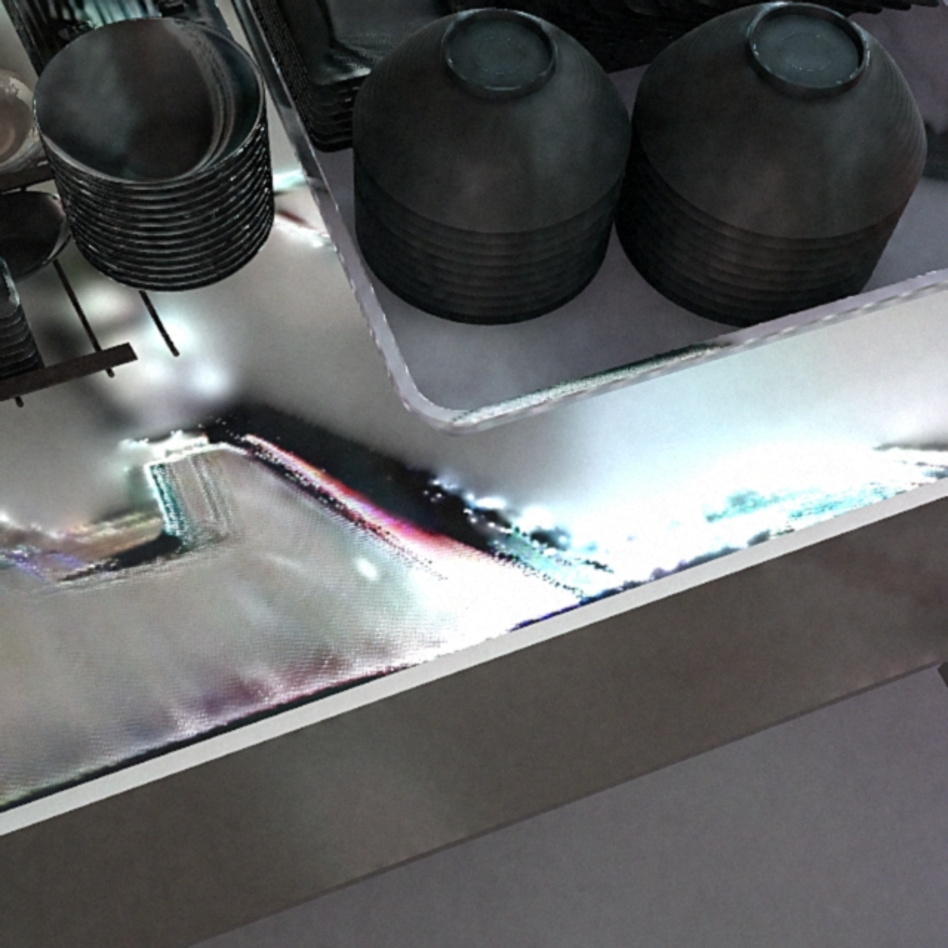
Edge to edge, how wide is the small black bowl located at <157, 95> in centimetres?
13.6 cm
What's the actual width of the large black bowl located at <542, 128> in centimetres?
15.3 cm
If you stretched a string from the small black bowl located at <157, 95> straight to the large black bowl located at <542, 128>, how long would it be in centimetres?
24.5 cm
